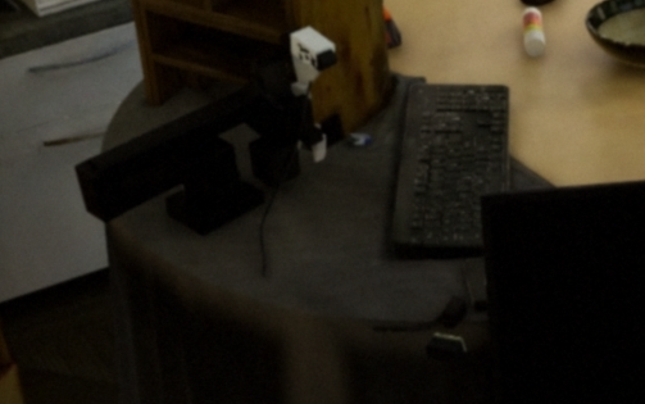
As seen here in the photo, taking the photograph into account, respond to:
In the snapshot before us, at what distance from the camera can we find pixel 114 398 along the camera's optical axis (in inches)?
131.21

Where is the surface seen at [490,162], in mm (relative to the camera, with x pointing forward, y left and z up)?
(2396, -218, 52)

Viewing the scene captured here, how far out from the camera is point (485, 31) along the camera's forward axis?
9.191 ft

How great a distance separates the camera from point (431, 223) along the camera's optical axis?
2.267m

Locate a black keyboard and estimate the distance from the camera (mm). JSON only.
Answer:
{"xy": [431, 180], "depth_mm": 2360}

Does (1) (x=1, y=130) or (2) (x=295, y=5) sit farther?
(1) (x=1, y=130)

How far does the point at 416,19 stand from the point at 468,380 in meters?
0.857

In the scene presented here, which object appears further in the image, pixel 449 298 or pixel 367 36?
pixel 367 36

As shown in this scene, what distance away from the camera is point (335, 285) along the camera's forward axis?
221.0cm

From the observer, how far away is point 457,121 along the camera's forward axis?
249.8 cm

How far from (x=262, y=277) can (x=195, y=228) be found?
0.487ft

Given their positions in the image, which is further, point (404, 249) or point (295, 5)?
point (295, 5)

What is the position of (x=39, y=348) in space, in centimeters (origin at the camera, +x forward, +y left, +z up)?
(350.1, 53.3, -27.5)

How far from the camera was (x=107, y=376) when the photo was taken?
339.6cm

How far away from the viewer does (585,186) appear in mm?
1995

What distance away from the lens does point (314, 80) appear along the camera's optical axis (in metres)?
2.365

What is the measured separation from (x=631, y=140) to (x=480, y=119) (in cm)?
20.5

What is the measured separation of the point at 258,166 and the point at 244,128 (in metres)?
0.166
